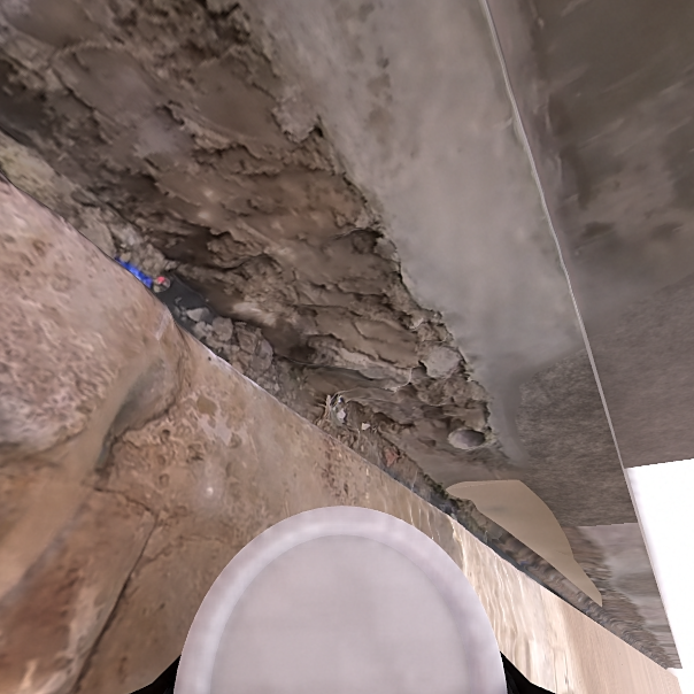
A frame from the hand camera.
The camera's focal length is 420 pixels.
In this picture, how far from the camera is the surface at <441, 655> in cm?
10.6 cm

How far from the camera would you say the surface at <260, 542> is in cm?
12.5 cm

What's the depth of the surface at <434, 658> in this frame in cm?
10.6 cm

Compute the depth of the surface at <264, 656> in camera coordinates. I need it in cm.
10.6 cm

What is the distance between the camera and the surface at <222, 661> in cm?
10.6 cm

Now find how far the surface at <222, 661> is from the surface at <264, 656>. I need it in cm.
1.1 cm

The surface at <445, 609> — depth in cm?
11.4 cm

